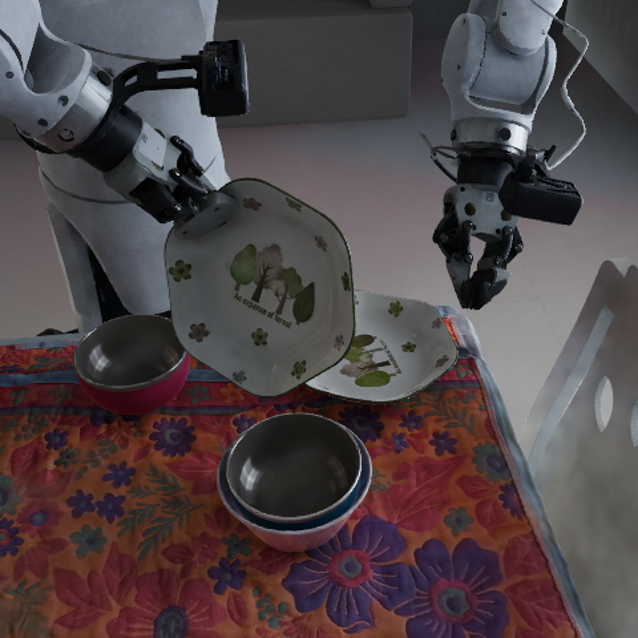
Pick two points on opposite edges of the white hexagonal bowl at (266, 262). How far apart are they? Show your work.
Physical size ≈ 20.1 cm
Opposite edges: (248, 178), (274, 397)
Size in the image = √((274 − 248)² + (397 − 178)²) = 221 px
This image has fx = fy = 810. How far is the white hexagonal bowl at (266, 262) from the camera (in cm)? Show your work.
Depth = focal length × physical size ÷ size in the image = 810 × 20.1 ÷ 221 = 73.7 cm
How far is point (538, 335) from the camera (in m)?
2.178
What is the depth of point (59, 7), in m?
0.749
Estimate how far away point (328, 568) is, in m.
0.728
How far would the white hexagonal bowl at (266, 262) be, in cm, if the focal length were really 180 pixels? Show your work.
Depth = focal length × physical size ÷ size in the image = 180 × 20.1 ÷ 221 = 16.4 cm
